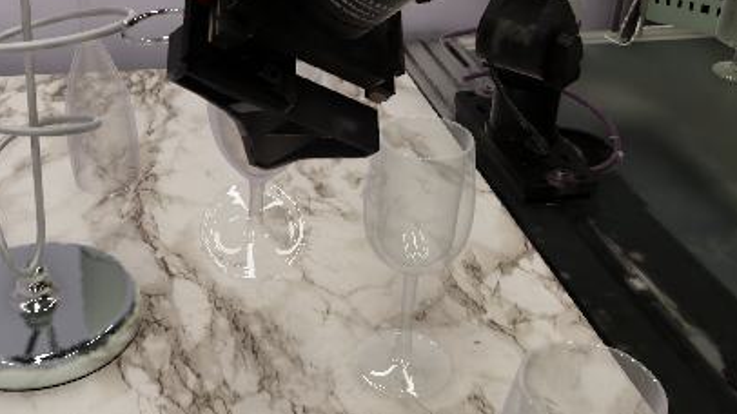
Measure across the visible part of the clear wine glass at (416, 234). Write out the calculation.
Real span ≈ 19.0 cm
Opposite edges: (405, 399), (425, 116)
Apparent span = sqrt((425 - 405)^2 + (399 - 116)^2) = 284 px
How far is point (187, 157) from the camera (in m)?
0.912
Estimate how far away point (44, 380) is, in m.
0.621
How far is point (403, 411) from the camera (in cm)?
61.6
